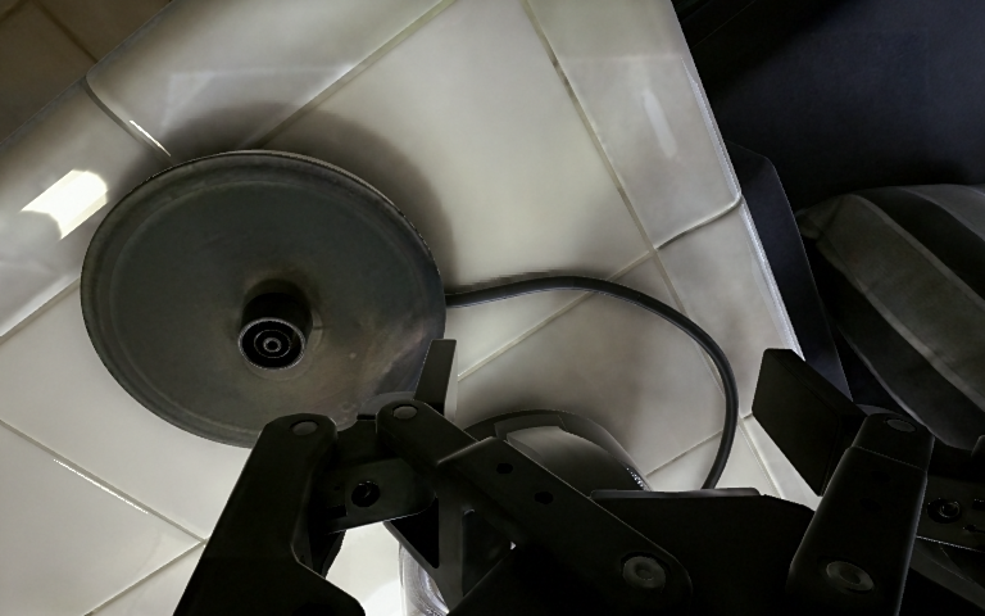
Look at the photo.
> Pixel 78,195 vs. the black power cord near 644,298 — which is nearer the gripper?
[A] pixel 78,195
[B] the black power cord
B
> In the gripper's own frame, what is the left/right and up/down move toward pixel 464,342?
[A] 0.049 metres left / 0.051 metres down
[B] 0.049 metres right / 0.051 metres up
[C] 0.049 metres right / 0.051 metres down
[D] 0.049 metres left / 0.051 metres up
A
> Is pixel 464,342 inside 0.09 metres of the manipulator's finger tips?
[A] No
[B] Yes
A
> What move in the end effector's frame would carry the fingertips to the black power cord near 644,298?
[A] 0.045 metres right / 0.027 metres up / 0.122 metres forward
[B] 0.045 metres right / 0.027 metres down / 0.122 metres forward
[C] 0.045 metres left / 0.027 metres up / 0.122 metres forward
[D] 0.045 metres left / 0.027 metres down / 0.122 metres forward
B
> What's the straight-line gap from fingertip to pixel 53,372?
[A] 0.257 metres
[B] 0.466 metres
A
